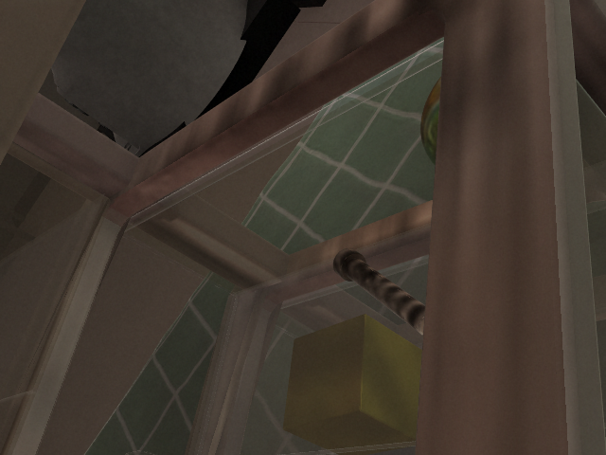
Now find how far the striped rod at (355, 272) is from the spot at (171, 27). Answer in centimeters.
34.9
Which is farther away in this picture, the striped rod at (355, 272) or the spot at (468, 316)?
striped rod at (355, 272)
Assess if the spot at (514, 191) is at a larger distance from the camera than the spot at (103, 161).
No.
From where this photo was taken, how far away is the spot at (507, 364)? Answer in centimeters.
7.2
